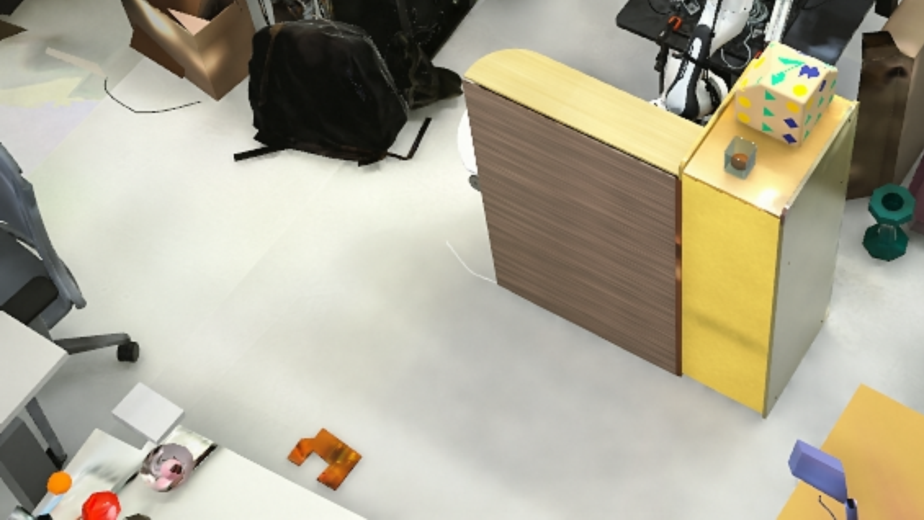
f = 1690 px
range the transparent container seen at (751, 149) to the black bag seen at (332, 98): 1.6m
deeper of the black bag seen at (332, 98) and the transparent container seen at (751, 149): The black bag
camera proximity the orange bracket seen at (344, 457) vs the beige patterned block: The beige patterned block
the beige patterned block span across: 0.2m
